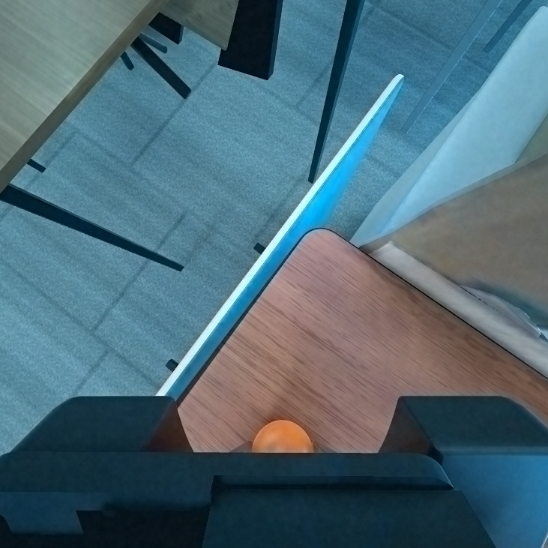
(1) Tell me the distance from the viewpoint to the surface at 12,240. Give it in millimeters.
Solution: That's 908 millimeters.
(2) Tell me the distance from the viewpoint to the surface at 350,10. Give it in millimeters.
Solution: That's 394 millimeters.
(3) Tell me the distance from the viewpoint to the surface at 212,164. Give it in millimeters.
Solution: That's 931 millimeters.
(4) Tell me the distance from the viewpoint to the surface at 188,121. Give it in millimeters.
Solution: That's 954 millimeters.
